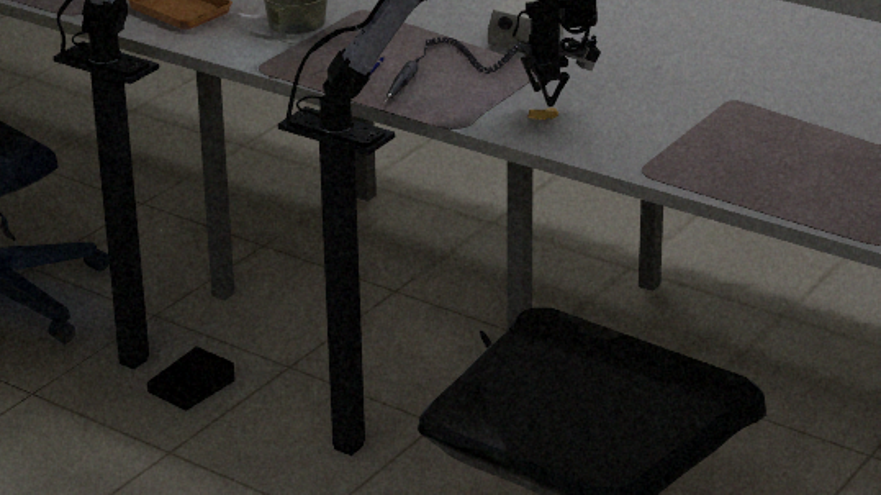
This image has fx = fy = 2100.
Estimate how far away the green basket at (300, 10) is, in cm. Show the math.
True span: about 13.5 cm
Opposite edges: (265, 7), (325, 7)
Span in the image = 325 - 265 = 60 px
Distance from the camera = focal length * true span / span in the image = 2100 * 13.5 / 60 = 472.5 cm
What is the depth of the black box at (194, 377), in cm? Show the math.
True span: about 16.8 cm
Opposite edges: (165, 399), (223, 357)
Span in the image = sqrt((223 - 165)^2 + (399 - 357)^2) = 72 px
Distance from the camera = focal length * true span / span in the image = 2100 * 16.8 / 72 = 490.0 cm
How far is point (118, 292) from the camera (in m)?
4.783
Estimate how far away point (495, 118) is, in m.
4.259
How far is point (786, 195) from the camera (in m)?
3.923
